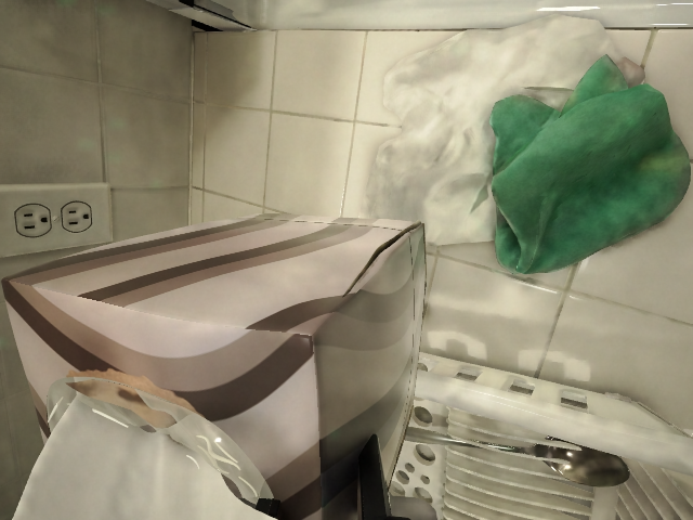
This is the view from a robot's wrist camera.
* **the green cloth located at <570, 185> distance from lens:** 274 mm
* **d(the green cloth located at <570, 185>, the metal spoon located at <582, 466>):** 226 mm
* **measured depth of the metal spoon located at <582, 466>:** 308 mm
* **the spot at <219, 364> distance from lens:** 88 mm
* **farther one between the spot at <238, 4> and the spot at <480, 316>:** the spot at <238, 4>
* **the spot at <684, 306> range from camera:** 274 mm
* **camera depth of the spot at <108, 368>:** 104 mm
